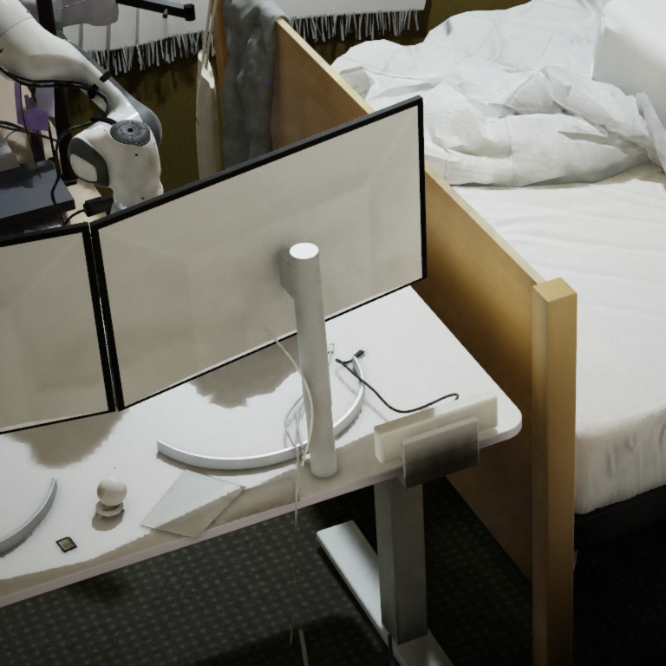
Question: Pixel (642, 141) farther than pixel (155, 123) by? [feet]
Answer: 2.5 feet behind.

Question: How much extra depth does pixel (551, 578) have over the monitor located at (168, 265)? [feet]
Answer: It's 2.2 feet deeper.

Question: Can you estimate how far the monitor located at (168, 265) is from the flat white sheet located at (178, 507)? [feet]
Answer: Close to 1.5 feet.

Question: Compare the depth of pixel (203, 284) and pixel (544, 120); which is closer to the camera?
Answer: Should be pixel (203, 284).

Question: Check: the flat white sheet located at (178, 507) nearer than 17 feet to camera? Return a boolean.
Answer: true

